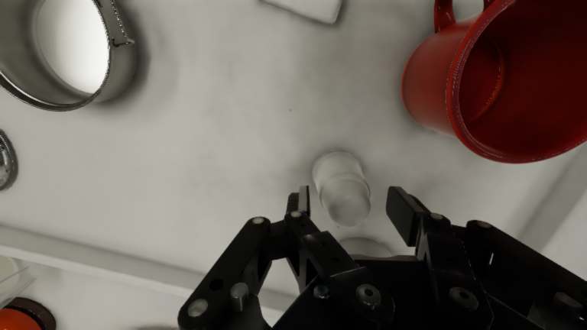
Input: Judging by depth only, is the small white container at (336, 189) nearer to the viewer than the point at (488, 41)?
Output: Yes
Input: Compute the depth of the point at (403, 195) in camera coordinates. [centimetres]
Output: 14.4 centimetres
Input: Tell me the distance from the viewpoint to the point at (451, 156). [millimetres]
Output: 212 millimetres
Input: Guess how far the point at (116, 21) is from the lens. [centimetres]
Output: 17.1 centimetres
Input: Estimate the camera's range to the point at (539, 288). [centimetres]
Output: 8.3 centimetres
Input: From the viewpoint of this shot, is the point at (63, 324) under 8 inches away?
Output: No
